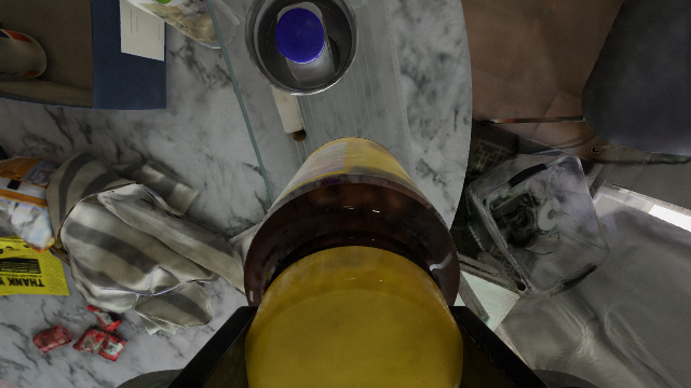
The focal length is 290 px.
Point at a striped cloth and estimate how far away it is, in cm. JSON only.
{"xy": [97, 237], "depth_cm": 39.9}
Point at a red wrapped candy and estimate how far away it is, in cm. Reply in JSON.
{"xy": [50, 338], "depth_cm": 50.3}
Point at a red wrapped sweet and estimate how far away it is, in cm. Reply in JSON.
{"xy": [86, 340], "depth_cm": 50.1}
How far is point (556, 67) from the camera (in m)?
1.06
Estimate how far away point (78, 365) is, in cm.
53.3
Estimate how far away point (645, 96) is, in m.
0.66
